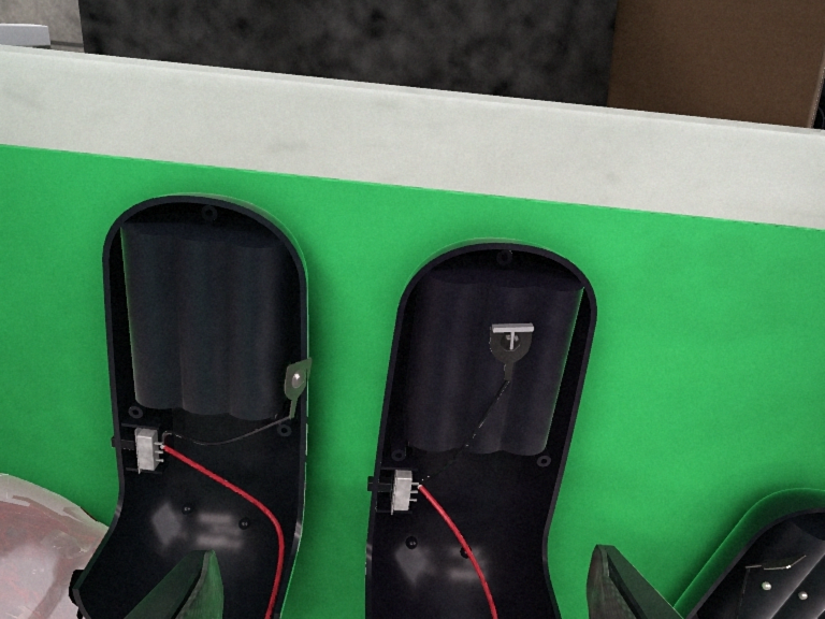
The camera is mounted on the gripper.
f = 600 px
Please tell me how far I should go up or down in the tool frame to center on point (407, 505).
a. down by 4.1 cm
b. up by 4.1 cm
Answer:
a. down by 4.1 cm
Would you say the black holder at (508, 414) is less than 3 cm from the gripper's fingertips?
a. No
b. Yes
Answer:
a. No
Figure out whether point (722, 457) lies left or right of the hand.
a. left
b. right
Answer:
b. right
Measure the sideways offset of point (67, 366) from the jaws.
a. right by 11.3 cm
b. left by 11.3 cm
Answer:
b. left by 11.3 cm
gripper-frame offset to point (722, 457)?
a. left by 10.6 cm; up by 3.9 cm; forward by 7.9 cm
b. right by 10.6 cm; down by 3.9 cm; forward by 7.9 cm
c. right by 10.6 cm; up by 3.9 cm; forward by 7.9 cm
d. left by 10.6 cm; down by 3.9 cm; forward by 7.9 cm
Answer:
b. right by 10.6 cm; down by 3.9 cm; forward by 7.9 cm
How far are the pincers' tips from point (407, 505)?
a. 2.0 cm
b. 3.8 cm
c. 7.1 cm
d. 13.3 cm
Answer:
c. 7.1 cm
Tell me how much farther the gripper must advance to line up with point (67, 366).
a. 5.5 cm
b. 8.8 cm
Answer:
b. 8.8 cm
